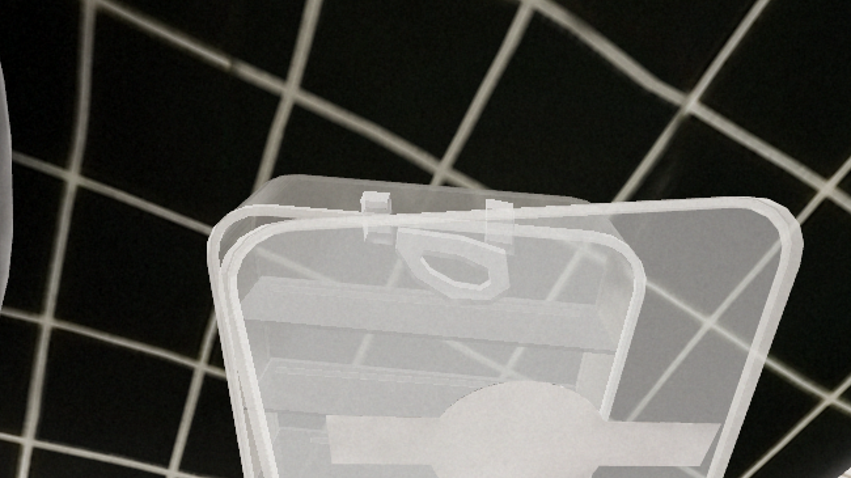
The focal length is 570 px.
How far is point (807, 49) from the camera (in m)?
0.097
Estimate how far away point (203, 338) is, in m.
0.132
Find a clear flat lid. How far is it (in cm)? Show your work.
Pixel: (530, 354)
Endpoints: (254, 436), (747, 410)
Span in pixels = √((747 - 254)² + (436 - 410)²) = 494 px
Real span ≈ 8.4 cm
Distance from the camera = focal length · real span / span in pixels = 570 · 8.4 / 494 = 9.7 cm
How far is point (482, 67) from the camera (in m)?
0.102
